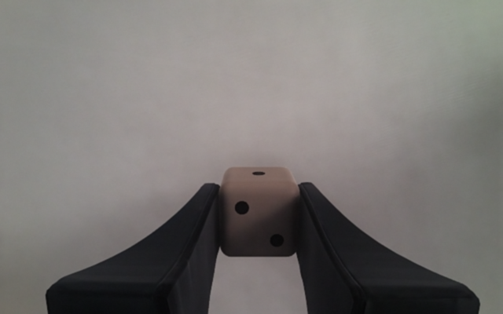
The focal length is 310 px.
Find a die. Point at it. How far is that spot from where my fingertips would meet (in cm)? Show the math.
Where the fingertips would meet: pixel (258, 205), depth ≈ 12.5 cm
Die: pixel (267, 200), depth ≈ 11.0 cm
Ahead = object depth − fingertip depth = 11.0 − 12.5 = -1.5 cm
Right of the fingertips ≈ 0.3 cm
Down from the fingertips ≈ -0.4 cm
Distance = √(ahead² + right² + down²) = √((-1.5)² + 0.3² + (-0.4)²) = 1.6 cm
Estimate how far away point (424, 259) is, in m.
0.201
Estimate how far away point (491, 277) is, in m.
0.206
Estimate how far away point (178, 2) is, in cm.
16.6
